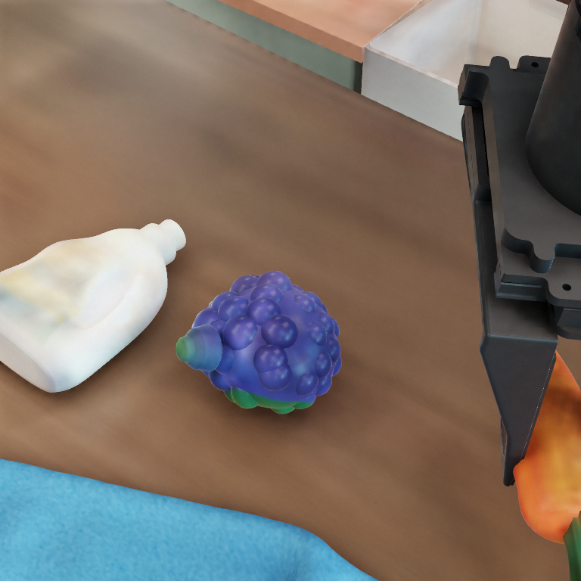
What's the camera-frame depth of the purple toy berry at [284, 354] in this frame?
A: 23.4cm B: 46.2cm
B: 46.2cm
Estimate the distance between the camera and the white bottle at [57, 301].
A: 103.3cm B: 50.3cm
B: 50.3cm
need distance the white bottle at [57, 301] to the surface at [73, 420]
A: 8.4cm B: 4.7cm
B: 4.7cm
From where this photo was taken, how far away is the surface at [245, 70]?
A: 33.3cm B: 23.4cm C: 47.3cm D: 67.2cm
D: 67.2cm
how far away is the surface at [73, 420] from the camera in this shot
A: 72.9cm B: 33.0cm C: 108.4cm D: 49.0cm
D: 49.0cm
